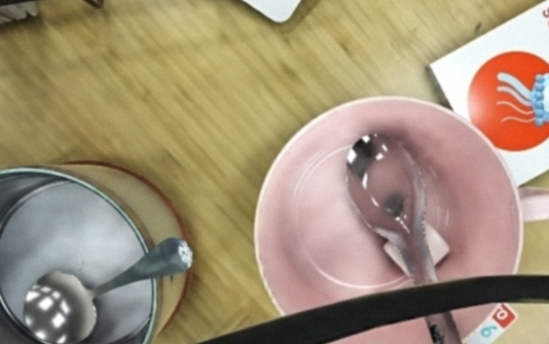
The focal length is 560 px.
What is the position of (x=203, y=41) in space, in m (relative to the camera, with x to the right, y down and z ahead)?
(-0.042, -0.077, 0.342)

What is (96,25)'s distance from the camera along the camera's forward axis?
0.344 meters

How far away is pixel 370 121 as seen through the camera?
31.9 cm

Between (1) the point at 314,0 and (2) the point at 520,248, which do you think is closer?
(2) the point at 520,248

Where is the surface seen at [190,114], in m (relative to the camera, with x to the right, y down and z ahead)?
(-0.050, -0.034, 0.344)

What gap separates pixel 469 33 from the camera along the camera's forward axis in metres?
0.337

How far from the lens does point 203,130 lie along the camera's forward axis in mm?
344

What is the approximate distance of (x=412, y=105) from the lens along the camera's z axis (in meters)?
0.266

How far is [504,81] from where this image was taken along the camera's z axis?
324mm

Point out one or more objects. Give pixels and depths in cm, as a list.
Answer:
- silver utensil (393, 197): 32.0 cm
- round steel spoon (64, 323): 32.2 cm
- white book (533, 82): 32.3 cm

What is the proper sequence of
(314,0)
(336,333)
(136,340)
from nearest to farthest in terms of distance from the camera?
(336,333)
(136,340)
(314,0)

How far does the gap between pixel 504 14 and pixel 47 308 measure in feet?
1.043

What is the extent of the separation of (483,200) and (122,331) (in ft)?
0.704

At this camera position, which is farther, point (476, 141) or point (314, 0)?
point (314, 0)

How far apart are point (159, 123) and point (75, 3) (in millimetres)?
84

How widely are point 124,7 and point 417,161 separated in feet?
0.643

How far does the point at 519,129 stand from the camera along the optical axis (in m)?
0.324

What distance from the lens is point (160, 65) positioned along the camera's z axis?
1.126 feet
